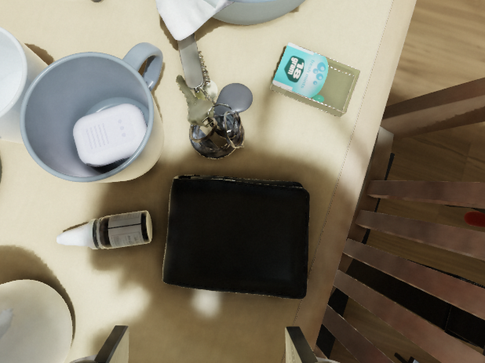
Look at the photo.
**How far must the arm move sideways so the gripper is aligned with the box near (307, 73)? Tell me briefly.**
About 86 mm to the right.

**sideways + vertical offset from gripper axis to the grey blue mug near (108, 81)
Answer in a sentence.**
The sideways and vertical offset from the gripper's axis to the grey blue mug near (108, 81) is 79 mm to the left and 160 mm up.

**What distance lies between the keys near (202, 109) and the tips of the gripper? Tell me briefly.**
Roughly 182 mm.

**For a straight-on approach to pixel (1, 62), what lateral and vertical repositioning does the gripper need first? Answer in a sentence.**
You'd go 177 mm to the left and 181 mm up.

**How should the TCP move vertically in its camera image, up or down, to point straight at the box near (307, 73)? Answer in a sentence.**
The gripper should go up.

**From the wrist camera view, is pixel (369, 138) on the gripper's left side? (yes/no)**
No.

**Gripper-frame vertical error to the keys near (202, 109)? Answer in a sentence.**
The gripper's vertical error to the keys near (202, 109), expressed in its own frame, is 144 mm up.

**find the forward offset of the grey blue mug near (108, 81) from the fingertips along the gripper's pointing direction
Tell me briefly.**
Roughly 77 mm.

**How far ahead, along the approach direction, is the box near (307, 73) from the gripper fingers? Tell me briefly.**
About 106 mm along the axis.

